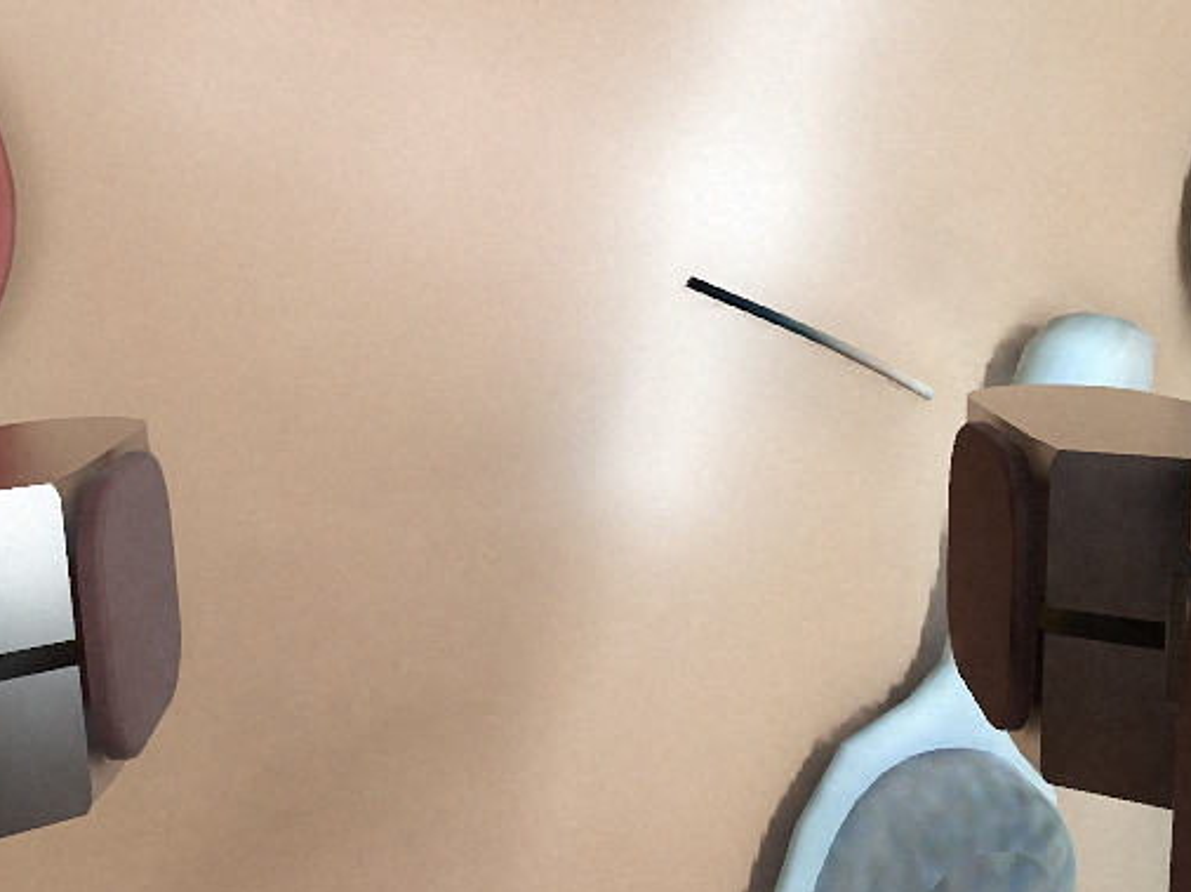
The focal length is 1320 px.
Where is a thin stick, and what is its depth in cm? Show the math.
Pixel: (832, 344)
Edge pixels: (690, 279), (934, 393)
Apparent size = sqrt((934 - 690)**2 + (393 - 279)**2) = 269 px
Actual size ~ 5.8 cm
Distance = focal length * actual size / apparent size = 1320 * 5.8 / 269 = 28.5 cm
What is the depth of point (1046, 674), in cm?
12.5
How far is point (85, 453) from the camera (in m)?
0.138
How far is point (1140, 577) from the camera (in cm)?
11.9
